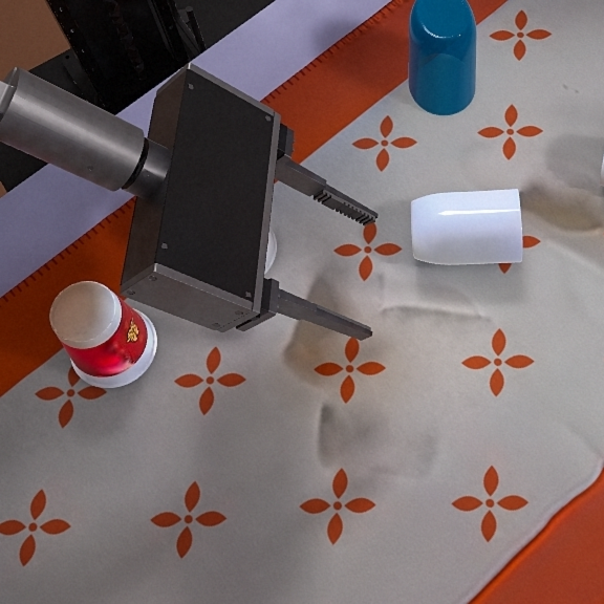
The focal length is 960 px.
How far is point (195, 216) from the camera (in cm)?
59.7
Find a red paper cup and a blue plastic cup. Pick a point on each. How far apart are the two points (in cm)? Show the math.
Red paper cup: at (114, 359), depth ≈ 76.8 cm
Blue plastic cup: at (445, 37), depth ≈ 80.5 cm
Offset across the image ≈ 37.9 cm
Depth offset = 80.5 − 76.8 = 3.7 cm
Distance = √(offset across the image² + depth offset²) = √(37.9² + 3.7²) = 38.1 cm
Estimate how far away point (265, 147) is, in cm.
66.1
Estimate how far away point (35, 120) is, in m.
0.54
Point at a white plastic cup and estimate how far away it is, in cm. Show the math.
Pixel: (434, 231)
Opposite edges: (411, 231), (521, 225)
Span in the image = √((521 − 411)² + (231 − 225)²) = 110 px
Actual span ≈ 9.1 cm
Distance = focal length × actual span ÷ span in the image = 960 × 9.1 ÷ 110 = 79.4 cm
